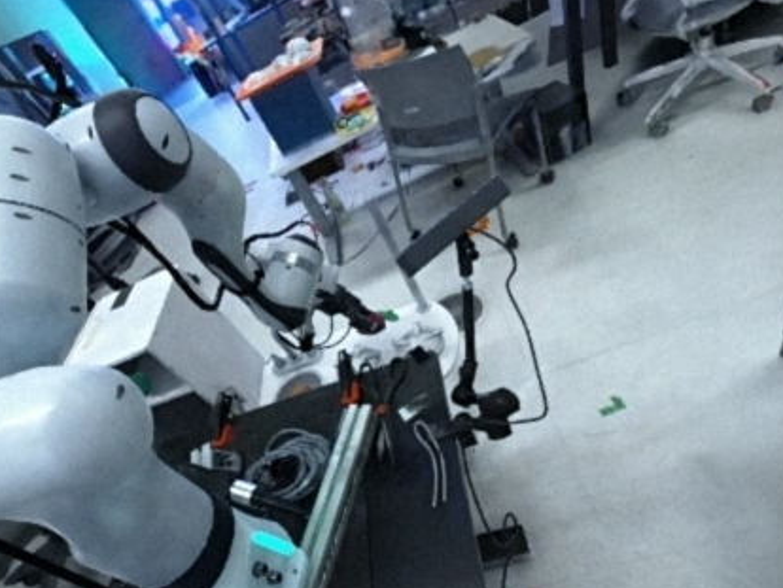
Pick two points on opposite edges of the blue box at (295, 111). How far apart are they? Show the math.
Actual size: about 31.0 cm
Endpoints: (265, 127), (327, 96)
Size in the image = sqrt((327 - 265)^2 + (127 - 96)^2) = 69 px
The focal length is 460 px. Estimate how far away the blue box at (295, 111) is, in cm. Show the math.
Depth = focal length * actual size / size in the image = 460 * 31.0 / 69 = 206.7 cm
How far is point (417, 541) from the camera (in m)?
0.61
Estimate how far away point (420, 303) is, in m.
1.25
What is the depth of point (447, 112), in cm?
169.4
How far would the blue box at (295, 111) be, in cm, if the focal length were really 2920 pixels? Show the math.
Depth = focal length * actual size / size in the image = 2920 * 31.0 / 69 = 1311.9 cm
